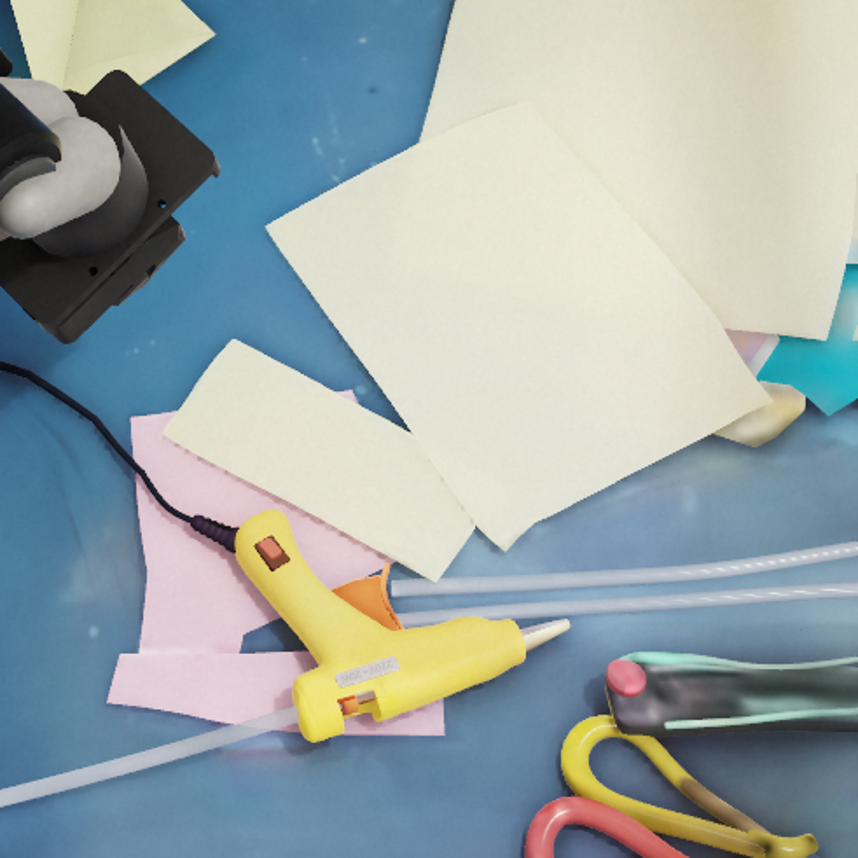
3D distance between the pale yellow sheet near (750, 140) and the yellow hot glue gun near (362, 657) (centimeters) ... 34.6
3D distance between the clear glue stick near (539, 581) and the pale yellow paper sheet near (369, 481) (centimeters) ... 9.2
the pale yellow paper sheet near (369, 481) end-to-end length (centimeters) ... 14.9
